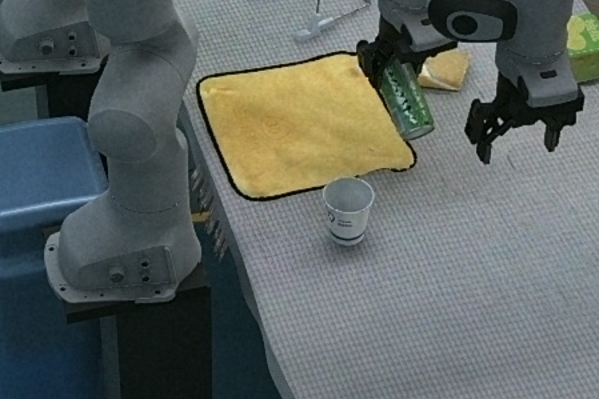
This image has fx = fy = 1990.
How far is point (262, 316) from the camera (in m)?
2.808
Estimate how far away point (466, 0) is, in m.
2.432
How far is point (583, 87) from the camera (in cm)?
316.1
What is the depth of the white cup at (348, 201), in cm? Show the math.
Physical span: about 9.9 cm
Edges: (348, 177), (348, 245)
Apparent span = 245 - 177 = 68 px
Depth = focal length * physical span / apparent span = 1990 * 9.9 / 68 = 289.7 cm
